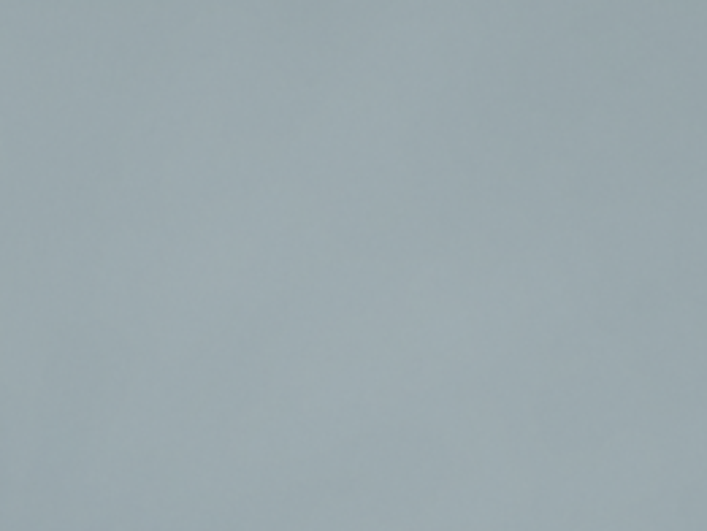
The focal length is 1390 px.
distant one of the spot at column 17, row 358, the spot at column 532, row 96 = The spot at column 532, row 96.
range to the spot at column 142, row 199 = 20 in.
deeper of the spot at column 621, row 321 and the spot at column 180, row 491 = The spot at column 621, row 321.
d(the spot at column 142, row 199, the spot at column 90, row 52) = 3 in.
